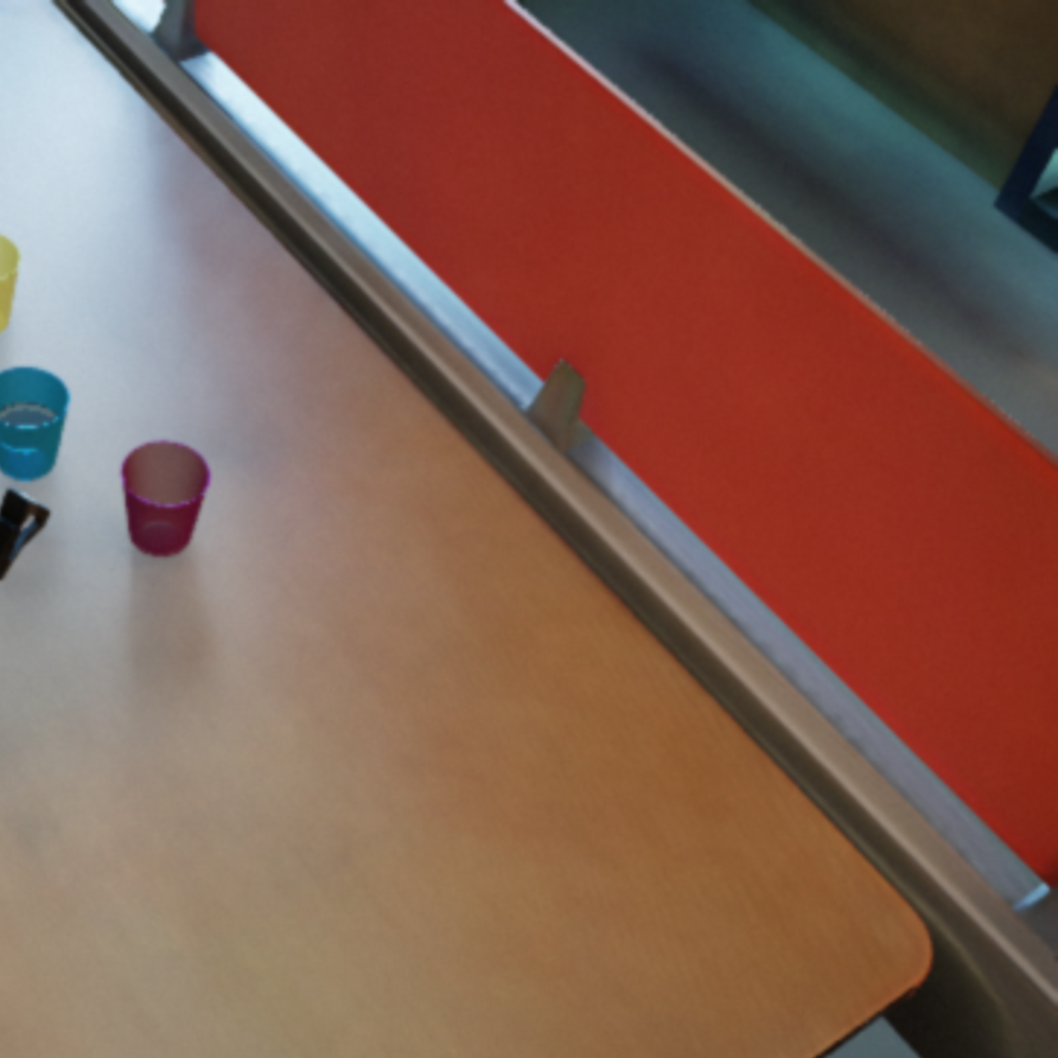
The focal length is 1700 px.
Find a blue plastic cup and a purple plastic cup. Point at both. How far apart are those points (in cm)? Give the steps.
Blue plastic cup: pixel (33, 392), depth ≈ 154.5 cm
Purple plastic cup: pixel (161, 491), depth ≈ 152.7 cm
Offset in the image plane ≈ 14.9 cm
Depth offset = 154.5 − 152.7 = 1.8 cm
Straight-line distance = √(offset in the image plane² + depth offset²) = √(14.9² + 1.8²) = 15.0 cm
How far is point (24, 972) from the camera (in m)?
1.241
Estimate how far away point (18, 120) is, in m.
1.898
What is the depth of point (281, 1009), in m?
1.248
